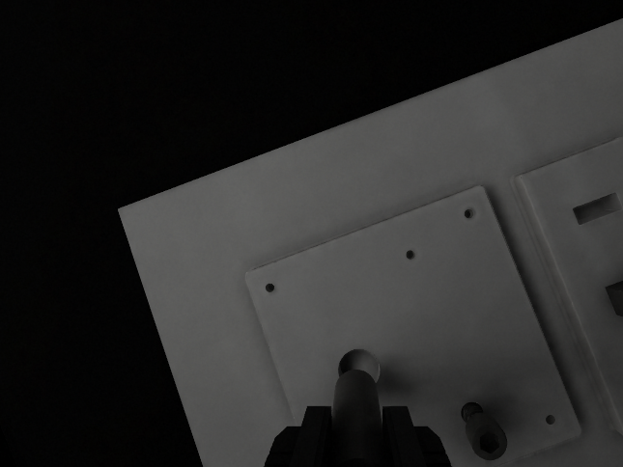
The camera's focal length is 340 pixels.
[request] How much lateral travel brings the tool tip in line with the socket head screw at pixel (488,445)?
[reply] Maybe 4.8 centimeters right.
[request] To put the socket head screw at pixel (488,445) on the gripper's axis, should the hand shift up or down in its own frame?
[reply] It's down.
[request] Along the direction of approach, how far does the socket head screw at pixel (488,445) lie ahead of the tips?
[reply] Approximately 3.5 centimeters.
